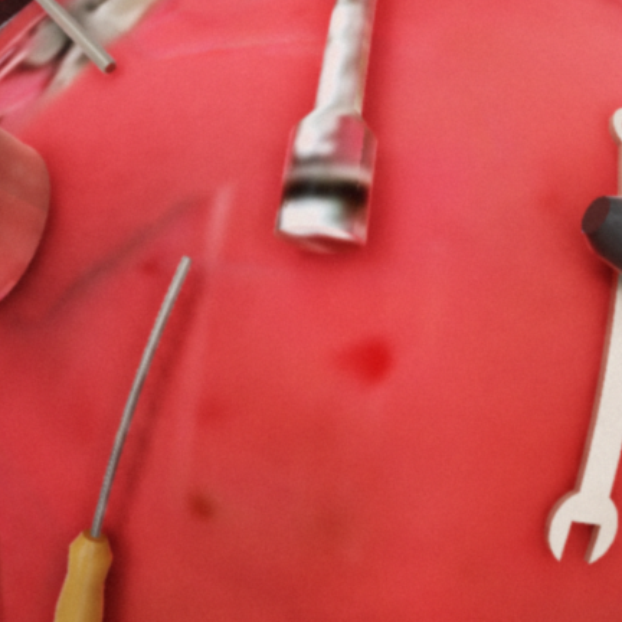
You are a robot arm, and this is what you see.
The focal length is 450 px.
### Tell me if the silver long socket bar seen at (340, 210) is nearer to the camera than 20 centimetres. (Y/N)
Y

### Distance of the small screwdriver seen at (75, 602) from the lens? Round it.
Looks like 10 centimetres.

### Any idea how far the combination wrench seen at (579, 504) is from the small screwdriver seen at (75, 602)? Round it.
Somewhere around 15 centimetres.

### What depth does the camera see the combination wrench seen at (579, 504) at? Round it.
Estimated at 10 centimetres.

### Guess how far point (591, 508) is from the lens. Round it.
Approximately 10 centimetres.

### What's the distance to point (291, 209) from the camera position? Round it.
Depth: 10 centimetres.

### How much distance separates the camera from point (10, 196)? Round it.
Approximately 11 centimetres.

